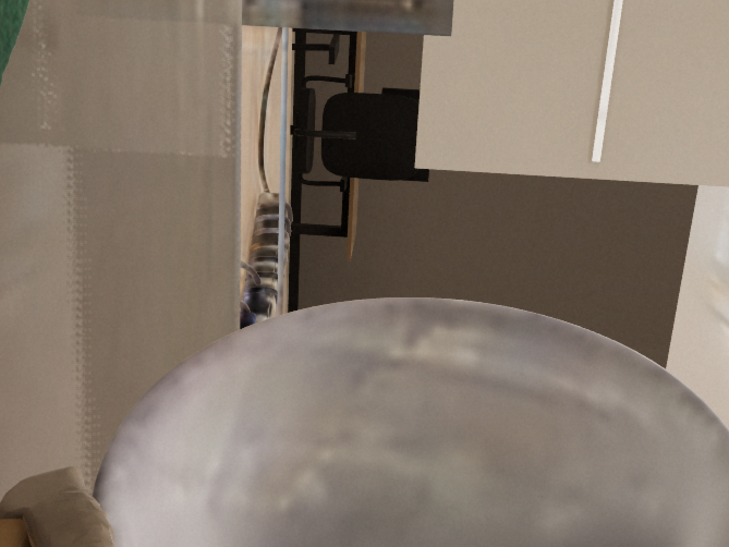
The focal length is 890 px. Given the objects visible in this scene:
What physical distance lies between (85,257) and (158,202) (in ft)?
0.334

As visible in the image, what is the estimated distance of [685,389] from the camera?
0.195 metres

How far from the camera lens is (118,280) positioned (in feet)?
1.191

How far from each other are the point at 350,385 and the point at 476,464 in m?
0.040

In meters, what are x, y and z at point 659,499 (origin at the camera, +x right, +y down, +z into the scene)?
(0.065, 0.050, 0.196)

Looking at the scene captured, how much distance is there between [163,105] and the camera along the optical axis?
0.421 meters

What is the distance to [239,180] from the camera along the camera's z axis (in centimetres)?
63.9

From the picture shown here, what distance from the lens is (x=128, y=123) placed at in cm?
36.6

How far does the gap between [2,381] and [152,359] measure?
0.546ft

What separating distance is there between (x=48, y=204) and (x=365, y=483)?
13.6 centimetres

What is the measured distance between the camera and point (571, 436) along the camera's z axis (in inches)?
8.67

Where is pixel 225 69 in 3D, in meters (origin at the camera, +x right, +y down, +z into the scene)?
(-0.087, -0.127, 0.565)

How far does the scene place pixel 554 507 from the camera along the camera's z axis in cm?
22.2

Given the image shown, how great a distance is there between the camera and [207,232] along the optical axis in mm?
537

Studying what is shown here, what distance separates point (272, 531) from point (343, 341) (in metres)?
0.051

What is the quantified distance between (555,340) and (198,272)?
332 millimetres

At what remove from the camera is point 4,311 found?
0.256 metres

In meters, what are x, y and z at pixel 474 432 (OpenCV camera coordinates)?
(0.029, 0.042, 0.234)
